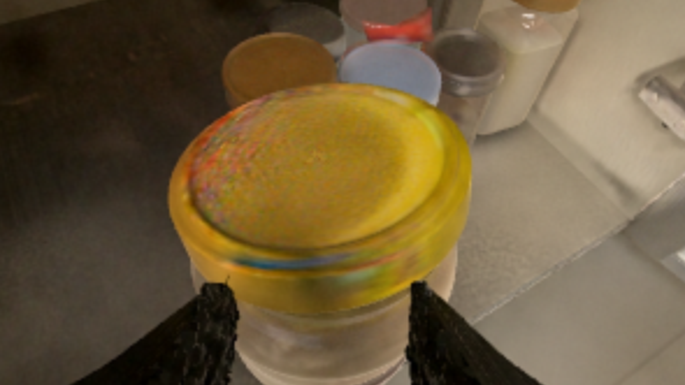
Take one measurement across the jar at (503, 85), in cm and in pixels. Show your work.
Physical span ~ 11.7 cm
Edges: (487, 134), (530, 9)
Span in the image = sqrt((530 - 487)**2 + (134 - 9)**2) = 132 px
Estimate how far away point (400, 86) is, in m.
0.277
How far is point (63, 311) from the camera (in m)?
0.302
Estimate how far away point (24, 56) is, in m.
0.430
